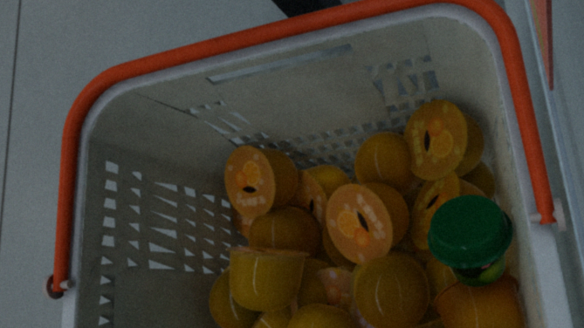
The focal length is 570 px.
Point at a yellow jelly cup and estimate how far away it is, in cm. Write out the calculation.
Location: (380, 300)
Opposite edges: (357, 307), (426, 277)
Size in the image = sqrt((426 - 357)^2 + (307 - 277)^2) = 75 px
True size ≈ 5.7 cm
Depth = focal length * true size / size in the image = 570 * 5.7 / 75 = 43.3 cm
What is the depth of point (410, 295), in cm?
41.7
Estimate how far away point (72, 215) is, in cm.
41.2
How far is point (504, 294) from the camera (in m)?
0.40
